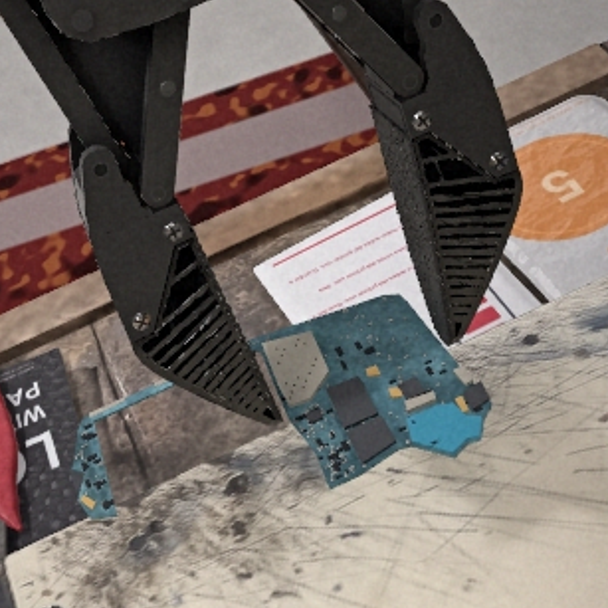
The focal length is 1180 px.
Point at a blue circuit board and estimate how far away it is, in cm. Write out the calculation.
Pixel: (375, 351)
Opposite edges: (289, 420), (457, 364)
Apparent span = sqrt((457 - 289)**2 + (420 - 364)**2) = 177 px
Real span ~ 4.9 cm
Depth = focal length * real span / apparent span = 1180 * 4.9 / 177 = 32.7 cm
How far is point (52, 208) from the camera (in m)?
1.03
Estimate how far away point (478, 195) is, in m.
0.30
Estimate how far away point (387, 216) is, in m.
0.55
